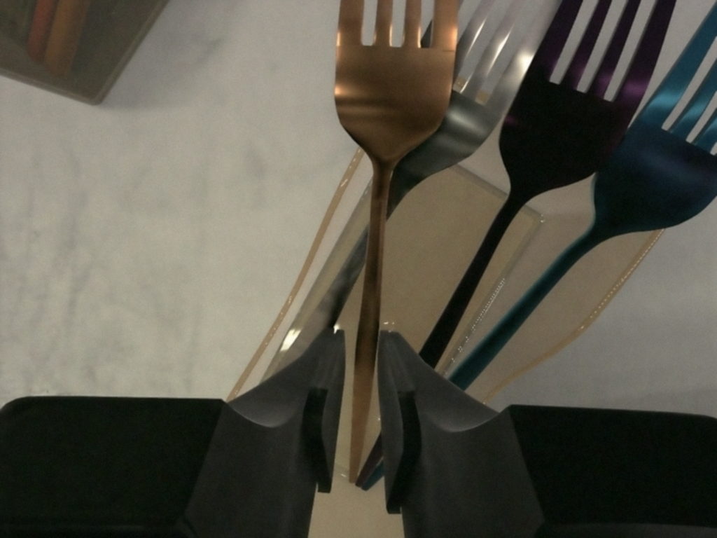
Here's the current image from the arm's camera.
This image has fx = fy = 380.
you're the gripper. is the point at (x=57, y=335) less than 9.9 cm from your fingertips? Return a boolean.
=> false
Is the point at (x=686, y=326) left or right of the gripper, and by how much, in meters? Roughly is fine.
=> right by 0.14 m
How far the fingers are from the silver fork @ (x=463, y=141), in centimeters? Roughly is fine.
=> 8 cm
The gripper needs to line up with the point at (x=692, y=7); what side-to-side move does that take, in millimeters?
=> right by 126 mm
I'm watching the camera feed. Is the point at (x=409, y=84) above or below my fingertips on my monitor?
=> above
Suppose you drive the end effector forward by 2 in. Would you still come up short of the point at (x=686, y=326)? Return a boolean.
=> false
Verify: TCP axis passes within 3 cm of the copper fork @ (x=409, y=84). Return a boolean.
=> false
